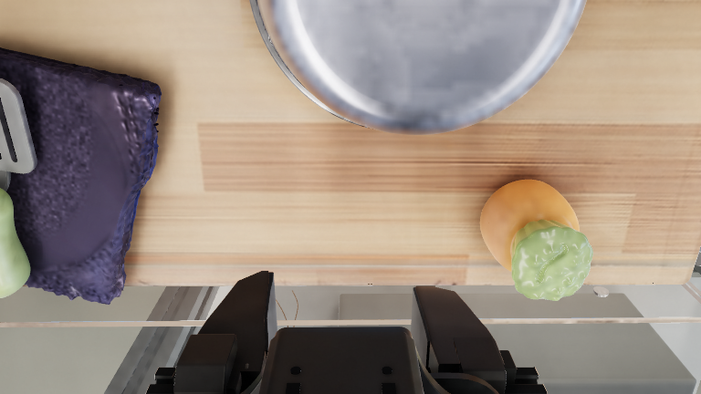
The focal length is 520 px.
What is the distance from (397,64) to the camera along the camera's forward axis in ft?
0.511

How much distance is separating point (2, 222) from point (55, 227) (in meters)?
0.019

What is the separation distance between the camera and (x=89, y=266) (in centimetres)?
22.0

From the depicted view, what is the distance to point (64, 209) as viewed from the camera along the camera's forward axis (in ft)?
0.692

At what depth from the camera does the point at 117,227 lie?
212mm

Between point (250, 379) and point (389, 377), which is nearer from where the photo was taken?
point (389, 377)

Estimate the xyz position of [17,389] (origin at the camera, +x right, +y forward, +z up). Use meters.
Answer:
(-0.612, 0.956, -0.355)

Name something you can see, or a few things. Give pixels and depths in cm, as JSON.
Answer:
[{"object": "toy", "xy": [529, 228], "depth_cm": 19.4}]

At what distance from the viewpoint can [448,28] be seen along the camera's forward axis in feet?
0.498

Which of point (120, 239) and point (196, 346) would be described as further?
point (120, 239)

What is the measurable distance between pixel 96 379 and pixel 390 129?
979 mm

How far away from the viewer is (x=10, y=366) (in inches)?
36.76

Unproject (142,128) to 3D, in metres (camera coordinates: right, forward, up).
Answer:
(-0.078, 0.195, 0.026)

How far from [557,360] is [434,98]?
0.454 metres

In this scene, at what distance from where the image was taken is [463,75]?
0.515 ft

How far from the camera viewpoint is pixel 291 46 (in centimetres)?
15.5

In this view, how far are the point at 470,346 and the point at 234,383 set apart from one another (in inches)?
2.36

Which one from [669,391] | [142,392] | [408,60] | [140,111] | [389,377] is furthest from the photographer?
[669,391]
